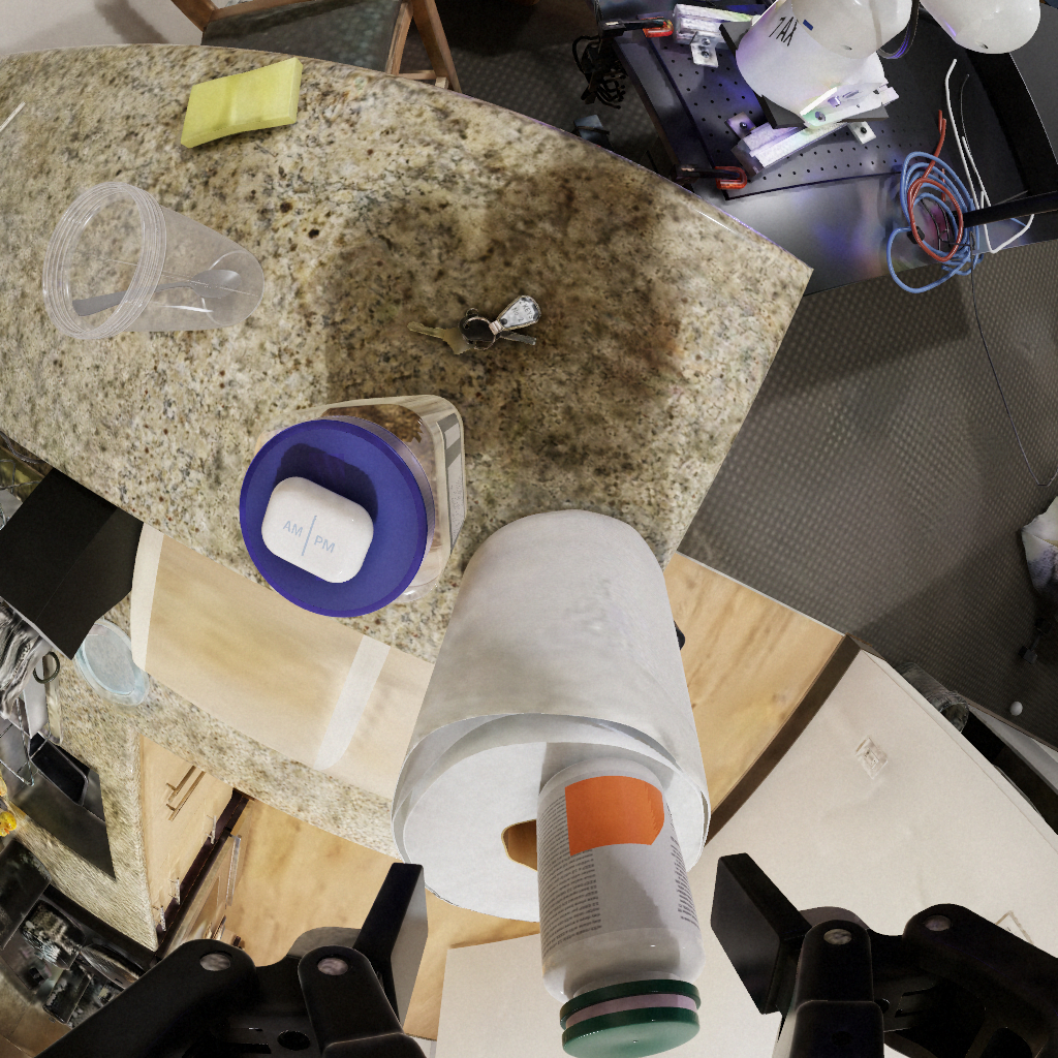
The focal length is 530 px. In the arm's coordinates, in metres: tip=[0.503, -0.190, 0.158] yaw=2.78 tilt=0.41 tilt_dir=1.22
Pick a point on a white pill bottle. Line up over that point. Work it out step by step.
White pill bottle: at (616, 931)
Going straight down, the gripper lands at: (551, 648)
Offset right in the picture: about 0.013 m
Offset up in the picture: about -0.024 m
Picture right, in the arm's axes = (cos(yaw), sin(yaw)) = (cos(2.78), sin(2.78)) = (-0.935, 0.354)
Picture up, in the arm's axes = (-sin(yaw), cos(yaw)) = (-0.354, -0.935)
Move = offset right * picture right + offset up * picture up = 0.013 * (-0.935, 0.354) + (-0.024) * (-0.354, -0.935) = (-0.004, 0.027) m
Goal = tip + move = (0.503, -0.190) + (-0.004, 0.027) = (0.499, -0.163) m
Distance to move = sqrt((-0.004)^2 + 0.027^2) = 0.027 m
Lined up already (within 0.02 m)? 0.027 >= 0.02, so no
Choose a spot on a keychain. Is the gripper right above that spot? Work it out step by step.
Keychain: at (491, 329)
Going straight down, the gripper lands at: (551, 648)
Offset right in the picture: about -0.038 m
Offset up in the picture: about 0.151 m
Picture right, in the arm's axes = (cos(yaw), sin(yaw)) = (cos(2.78), sin(2.78)) = (-0.935, 0.354)
Picture up, in the arm's axes = (-sin(yaw), cos(yaw)) = (-0.354, -0.935)
Move = offset right * picture right + offset up * picture up = -0.038 * (-0.935, 0.354) + 0.151 * (-0.354, -0.935) = (-0.018, -0.155) m
Goal = tip + move = (0.503, -0.190) + (-0.018, -0.155) = (0.485, -0.345) m
Distance to move = sqrt((-0.018)^2 + (-0.155)^2) = 0.156 m
Lined up (within 0.02 m)? 0.156 >= 0.02, so no
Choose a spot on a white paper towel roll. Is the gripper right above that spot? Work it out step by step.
White paper towel roll: at (517, 677)
Going straight down, the gripper lands at: (551, 648)
Offset right in the picture: about -0.015 m
Offset up in the picture: about -0.002 m
Picture right, in the arm's axes = (cos(yaw), sin(yaw)) = (cos(2.78), sin(2.78)) = (-0.935, 0.354)
Picture up, in the arm's axes = (-sin(yaw), cos(yaw)) = (-0.354, -0.935)
Move = offset right * picture right + offset up * picture up = -0.015 * (-0.935, 0.354) + (-0.002) * (-0.354, -0.935) = (0.015, -0.003) m
Goal = tip + move = (0.503, -0.190) + (0.015, -0.003) = (0.518, -0.193) m
Distance to move = sqrt(0.015^2 + (-0.003)^2) = 0.015 m
Lined up (within 0.02 m)? 0.015 < 0.02, so yes
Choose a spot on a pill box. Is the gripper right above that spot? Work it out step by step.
Pill box: at (290, 517)
Going straight down, the gripper lands at: (551, 648)
Offset right in the picture: about -0.131 m
Offset up in the picture: about 0.049 m
Picture right, in the arm's axes = (cos(yaw), sin(yaw)) = (cos(2.78), sin(2.78)) = (-0.935, 0.354)
Picture up, in the arm's axes = (-sin(yaw), cos(yaw)) = (-0.354, -0.935)
Move = offset right * picture right + offset up * picture up = -0.131 * (-0.935, 0.354) + 0.049 * (-0.354, -0.935) = (0.105, -0.092) m
Goal = tip + move = (0.503, -0.190) + (0.105, -0.092) = (0.608, -0.282) m
Distance to move = sqrt(0.105^2 + (-0.092)^2) = 0.140 m
Lined up (within 0.02 m)? 0.140 >= 0.02, so no
